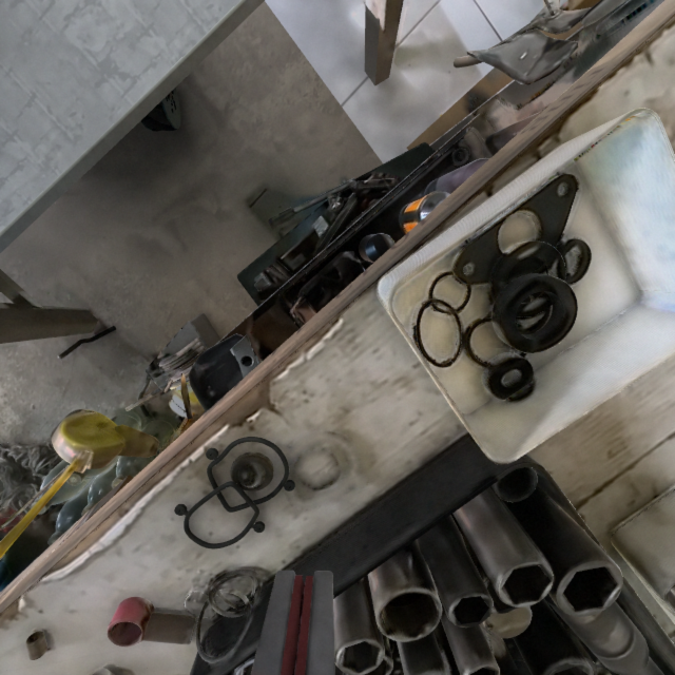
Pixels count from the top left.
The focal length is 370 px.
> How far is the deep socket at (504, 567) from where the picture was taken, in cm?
About 15.0 centimeters
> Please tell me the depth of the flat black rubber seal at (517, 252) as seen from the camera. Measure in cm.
About 16.3 centimeters
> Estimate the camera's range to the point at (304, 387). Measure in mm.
About 182 millimeters
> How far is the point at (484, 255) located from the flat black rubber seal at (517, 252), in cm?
About 1.4 centimeters
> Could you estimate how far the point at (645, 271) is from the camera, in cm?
About 17.0 centimeters
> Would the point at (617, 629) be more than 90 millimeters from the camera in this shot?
Yes
